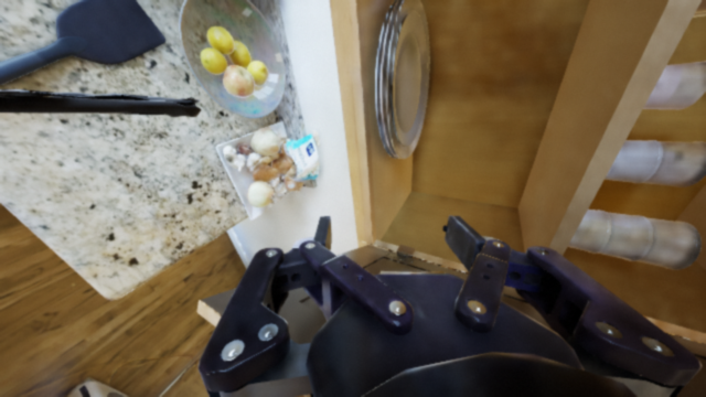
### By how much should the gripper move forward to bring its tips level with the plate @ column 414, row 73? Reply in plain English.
0.321 meters in the pointing direction.

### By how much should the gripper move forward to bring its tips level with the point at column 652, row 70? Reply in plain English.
0.081 meters in the pointing direction.

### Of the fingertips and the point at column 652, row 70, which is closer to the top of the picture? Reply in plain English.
The point at column 652, row 70 is closer to the top edge than the fingertips.

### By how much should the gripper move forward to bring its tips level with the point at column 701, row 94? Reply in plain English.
0.116 meters in the pointing direction.

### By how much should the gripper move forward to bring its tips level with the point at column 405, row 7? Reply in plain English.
0.251 meters in the pointing direction.

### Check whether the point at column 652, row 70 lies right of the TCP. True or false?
True

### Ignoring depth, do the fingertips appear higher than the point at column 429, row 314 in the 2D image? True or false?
True.

